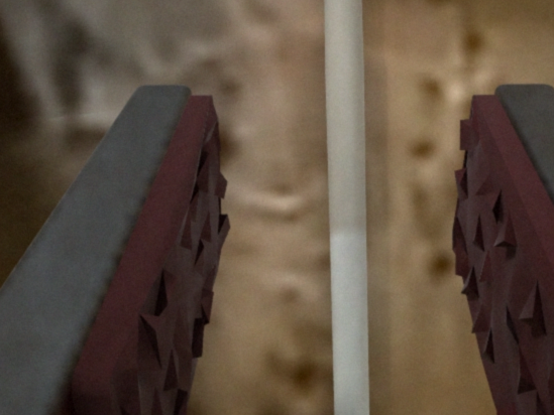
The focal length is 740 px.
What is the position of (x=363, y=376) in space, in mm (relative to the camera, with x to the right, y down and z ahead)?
(10, 19, 84)

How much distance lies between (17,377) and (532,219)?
0.033 metres

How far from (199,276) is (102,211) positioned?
0.51 inches

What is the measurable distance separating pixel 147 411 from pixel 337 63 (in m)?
0.060

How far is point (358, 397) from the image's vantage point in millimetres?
83

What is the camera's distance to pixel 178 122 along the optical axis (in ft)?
0.212

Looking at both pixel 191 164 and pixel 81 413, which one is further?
pixel 191 164

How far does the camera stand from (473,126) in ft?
0.218

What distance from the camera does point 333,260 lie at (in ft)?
0.288

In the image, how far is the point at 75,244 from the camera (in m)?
0.047

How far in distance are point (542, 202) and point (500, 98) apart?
0.019m

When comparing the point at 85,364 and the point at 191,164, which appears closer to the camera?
the point at 85,364

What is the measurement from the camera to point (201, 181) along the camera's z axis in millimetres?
61

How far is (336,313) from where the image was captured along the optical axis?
8.6 cm

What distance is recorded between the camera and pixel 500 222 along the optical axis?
5.7cm

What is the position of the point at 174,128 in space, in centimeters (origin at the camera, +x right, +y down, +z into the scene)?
(-0.9, -0.7, 6.3)
